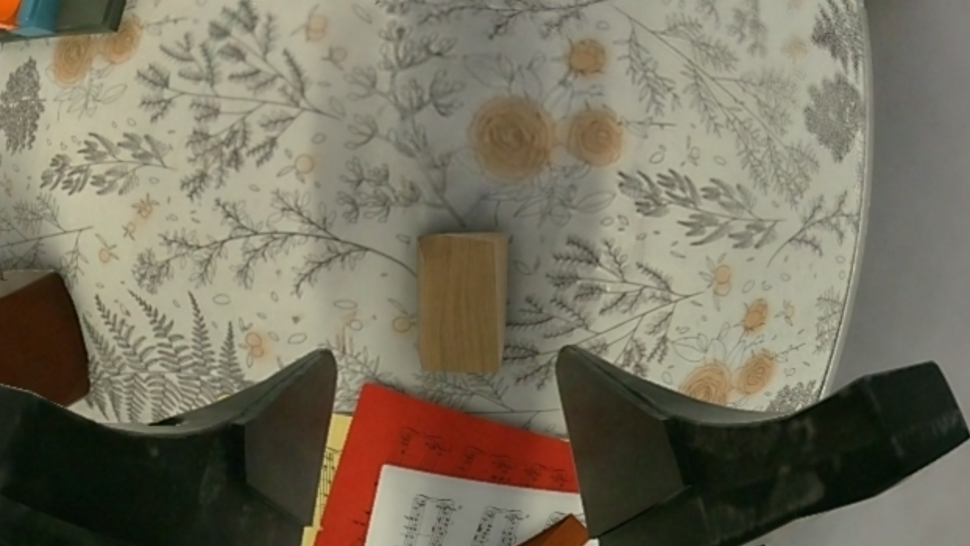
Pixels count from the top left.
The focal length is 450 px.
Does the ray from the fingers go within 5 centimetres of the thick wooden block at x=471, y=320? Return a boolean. true
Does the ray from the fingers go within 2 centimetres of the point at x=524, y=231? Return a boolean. false
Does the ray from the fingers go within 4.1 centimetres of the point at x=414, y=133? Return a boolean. true
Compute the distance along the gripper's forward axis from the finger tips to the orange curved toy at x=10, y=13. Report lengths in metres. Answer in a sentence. The approach-axis offset between the TCP and the orange curved toy at x=10, y=13 is 0.127 metres.
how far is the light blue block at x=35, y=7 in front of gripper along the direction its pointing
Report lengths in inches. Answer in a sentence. Depth-wise, along the approach, the light blue block at x=35, y=7 lies in front of the fingers by 5.2 inches.
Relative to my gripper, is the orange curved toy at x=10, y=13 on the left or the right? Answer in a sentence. For alignment with the orange curved toy at x=10, y=13, the direction of travel is left.
